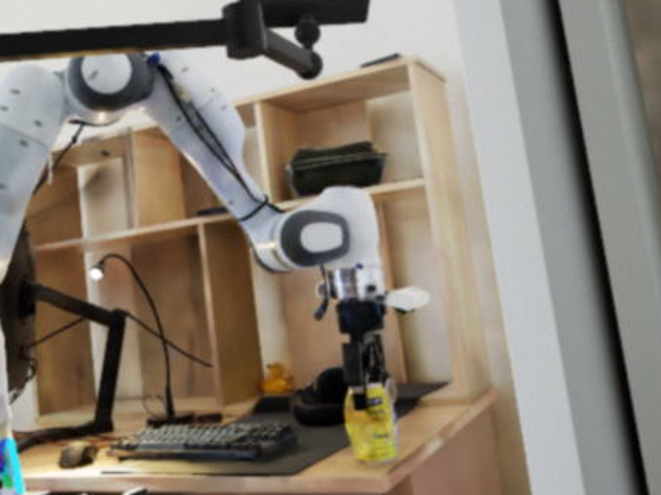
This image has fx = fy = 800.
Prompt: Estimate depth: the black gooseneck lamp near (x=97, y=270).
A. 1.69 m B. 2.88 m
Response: A

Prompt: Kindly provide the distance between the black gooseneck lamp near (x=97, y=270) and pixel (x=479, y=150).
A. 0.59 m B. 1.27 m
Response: B

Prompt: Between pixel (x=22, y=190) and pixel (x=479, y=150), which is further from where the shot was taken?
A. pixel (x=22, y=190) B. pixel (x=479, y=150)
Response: A

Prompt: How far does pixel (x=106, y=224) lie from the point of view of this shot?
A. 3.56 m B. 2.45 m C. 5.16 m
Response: B

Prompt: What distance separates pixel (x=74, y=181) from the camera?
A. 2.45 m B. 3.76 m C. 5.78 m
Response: A

